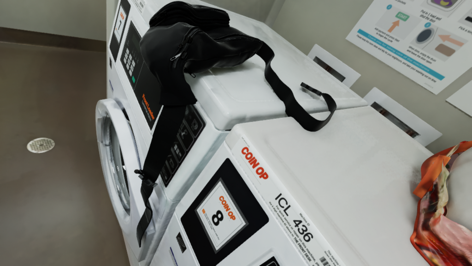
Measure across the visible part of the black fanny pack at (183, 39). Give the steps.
True span ≈ 13.6 cm
Edge pixels: (159, 10), (208, 69)
Span in the image = √((208 - 159)² + (69 - 10)²) = 77 px
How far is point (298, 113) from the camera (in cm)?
38.3
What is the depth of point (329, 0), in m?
0.898
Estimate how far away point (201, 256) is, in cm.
35.8
